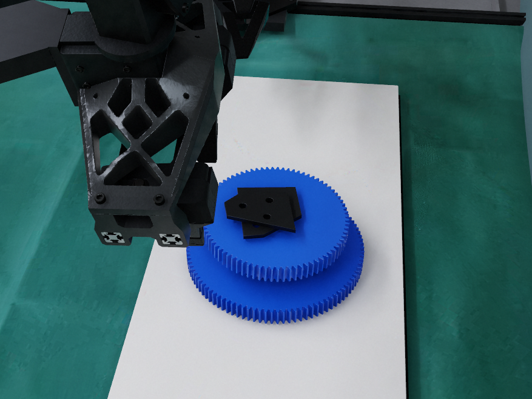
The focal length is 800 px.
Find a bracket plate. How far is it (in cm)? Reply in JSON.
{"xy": [282, 221], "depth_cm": 62.7}
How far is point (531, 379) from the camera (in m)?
0.604
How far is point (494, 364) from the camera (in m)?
0.615
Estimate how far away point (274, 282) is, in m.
0.640
